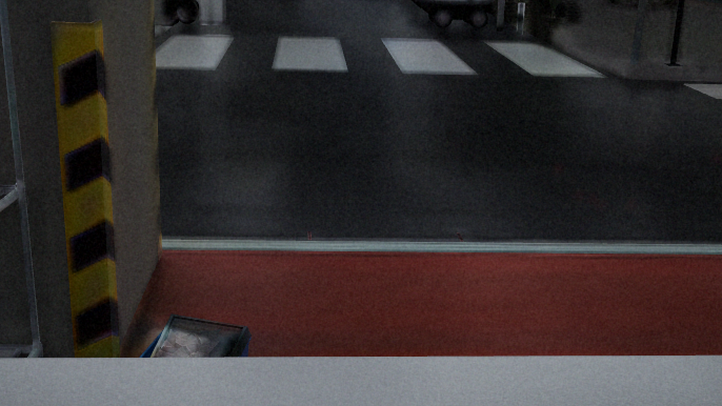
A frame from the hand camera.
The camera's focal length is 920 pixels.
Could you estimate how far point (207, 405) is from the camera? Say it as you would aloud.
Four hundred thirty-three millimetres.
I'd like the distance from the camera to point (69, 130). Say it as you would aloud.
One thousand nine hundred fifty-eight millimetres.
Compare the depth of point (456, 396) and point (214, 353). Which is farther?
Point (214, 353).
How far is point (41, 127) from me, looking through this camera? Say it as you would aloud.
One thousand nine hundred sixty-seven millimetres.
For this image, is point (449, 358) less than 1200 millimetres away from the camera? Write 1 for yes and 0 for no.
1
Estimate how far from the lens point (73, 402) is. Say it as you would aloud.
Four hundred thirty-one millimetres.
